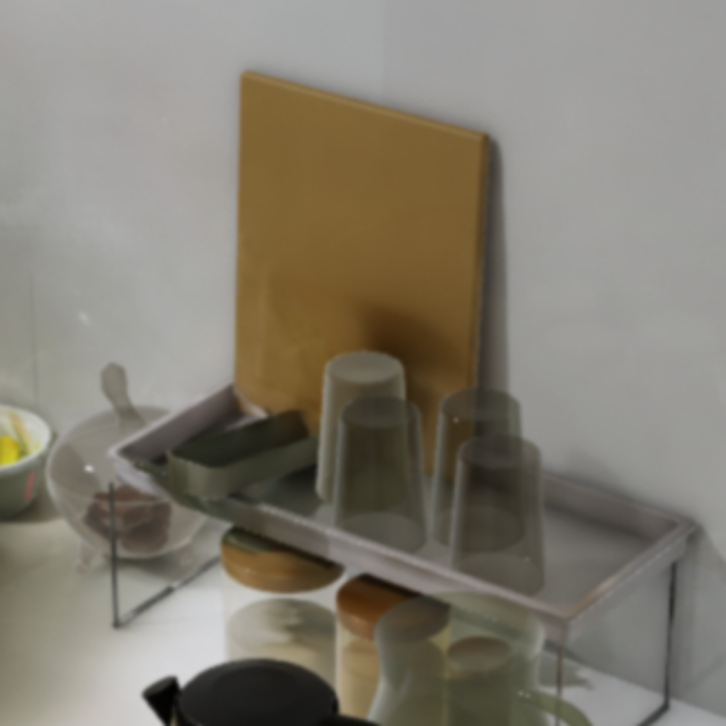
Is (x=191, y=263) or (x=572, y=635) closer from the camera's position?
(x=572, y=635)

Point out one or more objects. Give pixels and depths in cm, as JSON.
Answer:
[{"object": "upturned drinking glass", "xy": [503, 482], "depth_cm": 237.3}, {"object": "clear greenish pitcher", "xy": [460, 704], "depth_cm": 220.3}, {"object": "dark grey-green tray", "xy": [261, 442], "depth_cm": 260.4}]

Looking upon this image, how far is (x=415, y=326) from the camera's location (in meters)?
2.548

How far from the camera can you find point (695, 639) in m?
2.523

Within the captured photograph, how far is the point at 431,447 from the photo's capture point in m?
2.577

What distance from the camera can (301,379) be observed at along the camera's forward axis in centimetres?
263.8

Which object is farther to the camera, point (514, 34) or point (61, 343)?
point (61, 343)

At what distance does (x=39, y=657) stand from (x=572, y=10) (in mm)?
696

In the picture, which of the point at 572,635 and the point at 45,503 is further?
the point at 45,503

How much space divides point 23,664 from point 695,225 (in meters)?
0.666

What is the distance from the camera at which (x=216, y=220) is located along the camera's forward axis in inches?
104.95

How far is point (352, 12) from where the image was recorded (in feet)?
8.198

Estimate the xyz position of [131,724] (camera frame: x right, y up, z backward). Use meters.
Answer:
(-0.183, -0.286, -2.519)

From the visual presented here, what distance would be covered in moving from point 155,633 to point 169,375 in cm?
24.5

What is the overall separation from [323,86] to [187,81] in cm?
14.2

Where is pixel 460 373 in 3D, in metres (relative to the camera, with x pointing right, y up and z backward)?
(0.077, -0.008, -2.536)

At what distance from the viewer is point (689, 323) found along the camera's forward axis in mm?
2415

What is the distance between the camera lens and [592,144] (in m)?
2.408
